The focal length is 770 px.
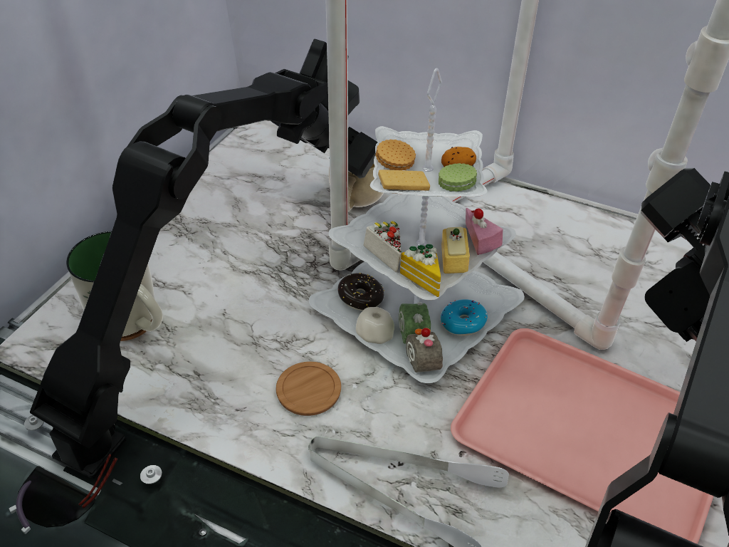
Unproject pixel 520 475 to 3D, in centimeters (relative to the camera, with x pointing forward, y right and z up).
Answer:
(94.6, 19.2, -24.8)

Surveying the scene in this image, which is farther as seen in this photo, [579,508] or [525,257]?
[525,257]

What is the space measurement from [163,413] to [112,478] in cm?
10.6

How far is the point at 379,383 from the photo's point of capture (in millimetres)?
1047

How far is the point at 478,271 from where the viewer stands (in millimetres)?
1211

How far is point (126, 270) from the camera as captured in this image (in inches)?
34.08

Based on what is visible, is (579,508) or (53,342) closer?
(579,508)

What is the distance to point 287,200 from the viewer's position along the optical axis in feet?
4.38

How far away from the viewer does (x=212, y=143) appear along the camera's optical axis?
148.4 centimetres

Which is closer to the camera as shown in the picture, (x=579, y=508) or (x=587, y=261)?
(x=579, y=508)

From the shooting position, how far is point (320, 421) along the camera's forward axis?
1001 millimetres

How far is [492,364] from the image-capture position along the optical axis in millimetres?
1055

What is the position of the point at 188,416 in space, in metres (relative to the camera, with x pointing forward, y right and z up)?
(1.004, -0.230, -0.186)

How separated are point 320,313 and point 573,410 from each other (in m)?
0.38

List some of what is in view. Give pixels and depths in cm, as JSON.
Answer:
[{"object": "round golden-tan baked treat", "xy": [386, 150], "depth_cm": 96.7}, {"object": "white cake slice", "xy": [379, 243], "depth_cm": 101.2}, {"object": "orange round cookie", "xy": [447, 157], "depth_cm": 96.5}, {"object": "grey brown roll cake", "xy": [422, 357], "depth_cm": 101.4}]

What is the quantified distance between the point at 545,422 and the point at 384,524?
0.26m

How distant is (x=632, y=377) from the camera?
1.05m

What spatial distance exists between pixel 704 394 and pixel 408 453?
510 millimetres
